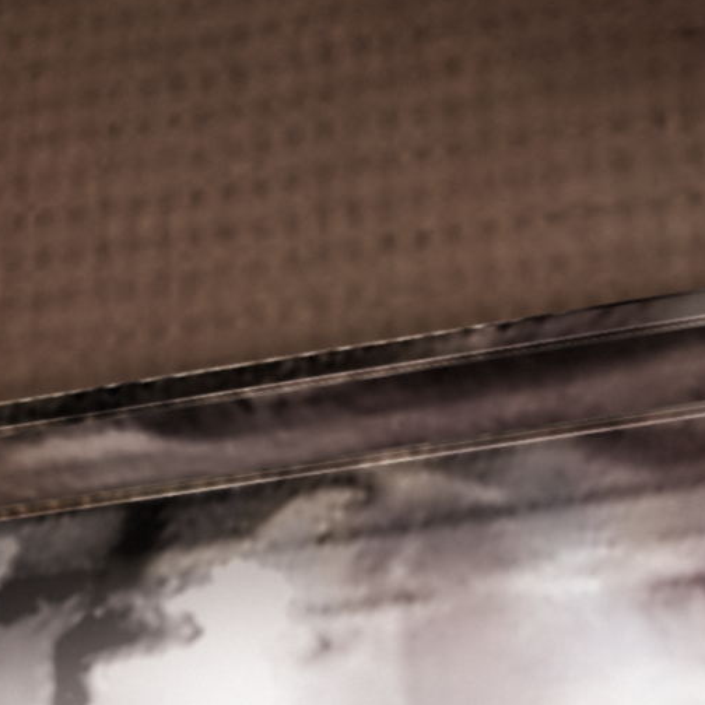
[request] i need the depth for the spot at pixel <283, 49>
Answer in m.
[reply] Around 0.394 meters
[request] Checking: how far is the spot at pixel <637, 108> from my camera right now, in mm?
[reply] Around 358 millimeters
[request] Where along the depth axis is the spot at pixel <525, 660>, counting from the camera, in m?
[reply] Around 0.310 meters
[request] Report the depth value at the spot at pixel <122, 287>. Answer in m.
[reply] Around 0.378 meters
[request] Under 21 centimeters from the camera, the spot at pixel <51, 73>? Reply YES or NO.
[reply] NO
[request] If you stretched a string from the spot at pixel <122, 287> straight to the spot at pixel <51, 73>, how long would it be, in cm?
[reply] Around 7.0 centimeters
